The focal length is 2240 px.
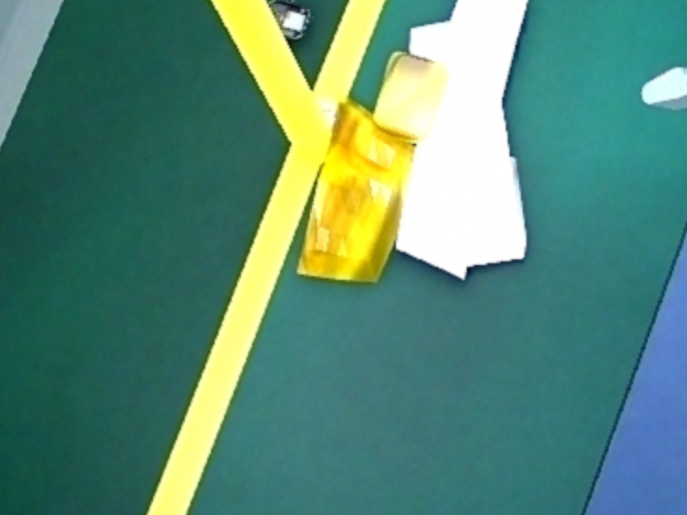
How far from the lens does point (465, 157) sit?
2114 mm

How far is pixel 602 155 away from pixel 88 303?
51.0 cm

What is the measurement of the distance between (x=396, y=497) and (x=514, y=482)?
0.355ft

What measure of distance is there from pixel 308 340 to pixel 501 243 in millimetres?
202

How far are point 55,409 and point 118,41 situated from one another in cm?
37.2

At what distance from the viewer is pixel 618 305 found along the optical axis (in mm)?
2076

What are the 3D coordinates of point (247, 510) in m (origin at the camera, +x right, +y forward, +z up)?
(-0.089, 2.076, -0.233)

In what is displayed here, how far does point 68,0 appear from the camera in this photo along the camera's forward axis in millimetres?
2233

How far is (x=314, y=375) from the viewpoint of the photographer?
6.887 ft

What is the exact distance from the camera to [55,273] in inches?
85.15

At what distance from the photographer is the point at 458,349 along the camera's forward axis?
2.087 metres

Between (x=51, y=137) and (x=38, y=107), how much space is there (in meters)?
0.035

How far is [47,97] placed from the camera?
2210 millimetres

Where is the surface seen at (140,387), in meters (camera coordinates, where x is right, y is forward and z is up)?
(-0.192, 2.122, -0.123)

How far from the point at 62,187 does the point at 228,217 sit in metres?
0.170

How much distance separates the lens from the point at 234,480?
82.09 inches

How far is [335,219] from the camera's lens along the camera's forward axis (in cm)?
208.7

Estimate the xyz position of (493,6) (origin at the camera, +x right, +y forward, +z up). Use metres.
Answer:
(0.145, 2.148, 0.242)
